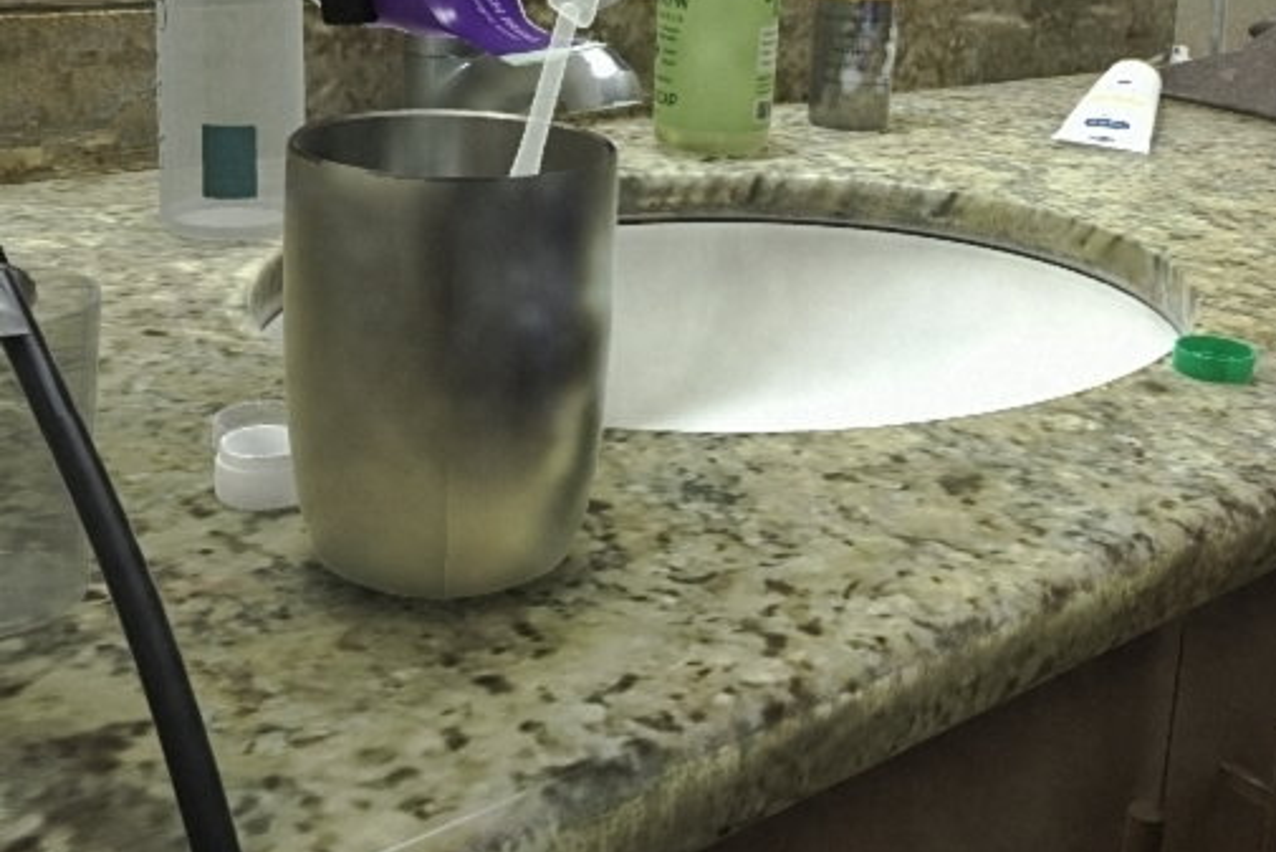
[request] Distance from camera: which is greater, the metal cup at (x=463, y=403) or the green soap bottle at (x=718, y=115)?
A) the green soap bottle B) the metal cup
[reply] A)
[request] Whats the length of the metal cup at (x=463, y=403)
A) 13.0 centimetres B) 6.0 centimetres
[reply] A)
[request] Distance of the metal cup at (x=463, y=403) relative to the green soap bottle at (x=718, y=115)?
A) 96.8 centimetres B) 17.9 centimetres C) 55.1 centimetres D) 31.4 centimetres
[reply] C)
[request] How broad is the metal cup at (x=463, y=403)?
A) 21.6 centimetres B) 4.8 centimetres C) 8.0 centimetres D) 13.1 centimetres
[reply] C)
